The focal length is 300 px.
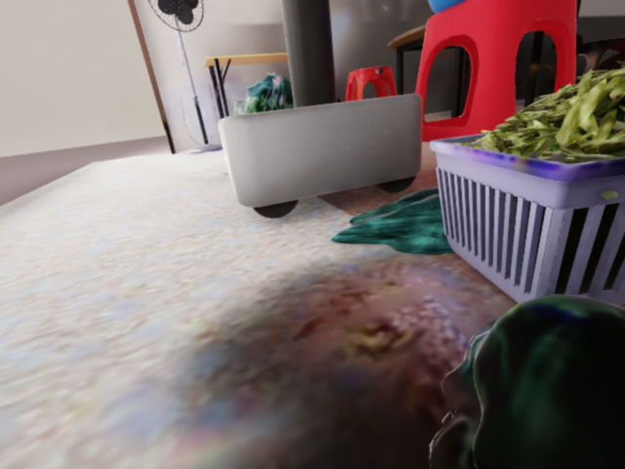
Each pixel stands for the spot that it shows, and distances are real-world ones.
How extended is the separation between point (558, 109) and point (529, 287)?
229 millimetres

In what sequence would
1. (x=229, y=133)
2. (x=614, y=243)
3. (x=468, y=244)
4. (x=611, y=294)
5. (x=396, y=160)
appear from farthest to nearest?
(x=396, y=160), (x=229, y=133), (x=468, y=244), (x=611, y=294), (x=614, y=243)

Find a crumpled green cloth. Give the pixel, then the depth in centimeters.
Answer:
(416, 234), 56.4 centimeters

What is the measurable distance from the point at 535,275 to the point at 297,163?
0.510 metres

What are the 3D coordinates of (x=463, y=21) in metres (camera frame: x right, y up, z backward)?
(0.377, 0.531, -0.748)

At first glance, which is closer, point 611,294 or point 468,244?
point 611,294

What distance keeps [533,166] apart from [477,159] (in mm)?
91

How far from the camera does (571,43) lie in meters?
0.748

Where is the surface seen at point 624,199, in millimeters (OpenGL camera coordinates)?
(292, 32, -280)

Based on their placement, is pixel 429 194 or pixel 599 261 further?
pixel 429 194

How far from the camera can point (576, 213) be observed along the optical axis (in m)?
0.310

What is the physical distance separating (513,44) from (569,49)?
0.204 metres

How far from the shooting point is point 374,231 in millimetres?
592

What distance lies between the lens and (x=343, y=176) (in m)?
0.745

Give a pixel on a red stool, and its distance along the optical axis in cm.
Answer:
[358, 80], 208.0 cm

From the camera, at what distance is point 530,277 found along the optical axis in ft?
1.131

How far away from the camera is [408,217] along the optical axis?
0.596 metres

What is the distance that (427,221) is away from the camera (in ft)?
1.893

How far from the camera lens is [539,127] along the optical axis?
37.1 cm
